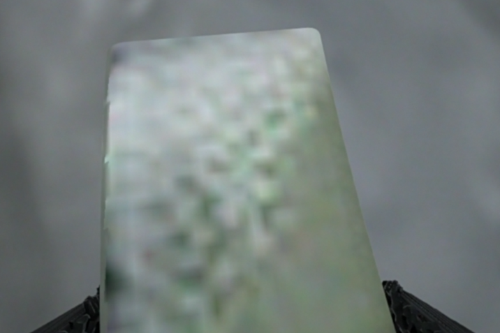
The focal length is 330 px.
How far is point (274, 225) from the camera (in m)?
0.08
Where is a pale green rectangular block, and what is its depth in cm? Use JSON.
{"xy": [268, 259], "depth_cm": 7.5}
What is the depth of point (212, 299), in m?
0.07
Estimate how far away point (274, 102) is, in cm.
8.8
